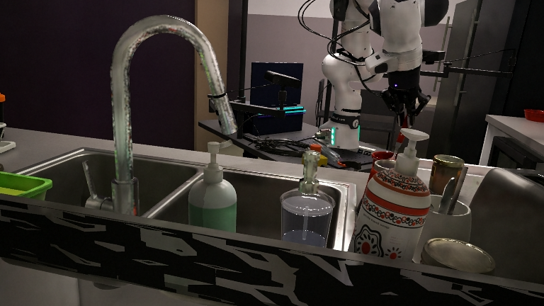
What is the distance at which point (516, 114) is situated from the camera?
7.752 feet

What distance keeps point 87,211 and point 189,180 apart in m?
0.422

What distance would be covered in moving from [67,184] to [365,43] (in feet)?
3.709

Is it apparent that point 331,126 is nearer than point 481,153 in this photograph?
Yes

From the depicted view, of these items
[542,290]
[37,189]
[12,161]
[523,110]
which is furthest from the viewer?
[523,110]

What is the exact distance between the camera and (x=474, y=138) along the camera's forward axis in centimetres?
260.9

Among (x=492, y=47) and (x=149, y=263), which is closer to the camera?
(x=149, y=263)

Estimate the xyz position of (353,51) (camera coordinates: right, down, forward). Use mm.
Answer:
(313, -392, 1469)

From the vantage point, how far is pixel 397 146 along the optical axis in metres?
1.024

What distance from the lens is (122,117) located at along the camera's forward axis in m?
0.629

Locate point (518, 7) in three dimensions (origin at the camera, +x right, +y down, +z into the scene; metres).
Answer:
(1.428, -0.844, 2.207)

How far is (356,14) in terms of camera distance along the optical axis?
1.275m

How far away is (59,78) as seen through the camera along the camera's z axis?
214.1 centimetres

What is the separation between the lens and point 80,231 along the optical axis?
55.4cm

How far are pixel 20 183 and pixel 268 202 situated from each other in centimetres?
57.7

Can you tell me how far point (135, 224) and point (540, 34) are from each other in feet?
8.419

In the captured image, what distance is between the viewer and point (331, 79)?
5.202 feet

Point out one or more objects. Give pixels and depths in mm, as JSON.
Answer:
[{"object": "clear soap dispenser", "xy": [304, 216], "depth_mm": 564}, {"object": "patterned soap bottle", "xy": [400, 205], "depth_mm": 484}, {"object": "faucet", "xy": [136, 32], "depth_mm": 612}]
